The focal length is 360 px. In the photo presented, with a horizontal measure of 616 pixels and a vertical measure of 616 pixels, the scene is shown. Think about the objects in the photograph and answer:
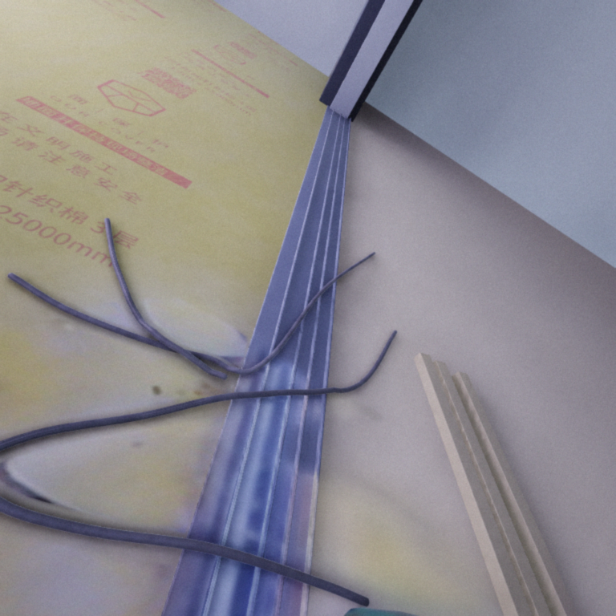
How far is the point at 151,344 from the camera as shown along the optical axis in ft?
1.674

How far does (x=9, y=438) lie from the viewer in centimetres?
36.1

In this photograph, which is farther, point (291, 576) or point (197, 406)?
point (197, 406)

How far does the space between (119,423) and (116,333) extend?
0.132m

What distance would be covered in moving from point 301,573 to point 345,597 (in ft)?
0.195

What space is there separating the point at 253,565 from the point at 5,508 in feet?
0.786

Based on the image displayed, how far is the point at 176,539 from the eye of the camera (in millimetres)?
360

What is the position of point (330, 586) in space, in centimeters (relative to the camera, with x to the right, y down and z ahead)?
(2.5, 31.0, 40.1)

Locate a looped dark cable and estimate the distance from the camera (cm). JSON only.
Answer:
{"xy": [24, 513], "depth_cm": 33.1}

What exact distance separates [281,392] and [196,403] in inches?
4.90

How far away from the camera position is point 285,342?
614 mm

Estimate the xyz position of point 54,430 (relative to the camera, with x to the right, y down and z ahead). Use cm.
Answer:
(-27.0, 13.0, 38.4)

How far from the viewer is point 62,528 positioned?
338 mm

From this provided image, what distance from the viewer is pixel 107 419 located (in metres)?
0.417

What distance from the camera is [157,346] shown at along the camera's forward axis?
1.685 feet

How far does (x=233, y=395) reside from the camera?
1.607 ft

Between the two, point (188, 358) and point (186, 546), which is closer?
point (186, 546)

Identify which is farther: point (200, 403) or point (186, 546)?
point (200, 403)
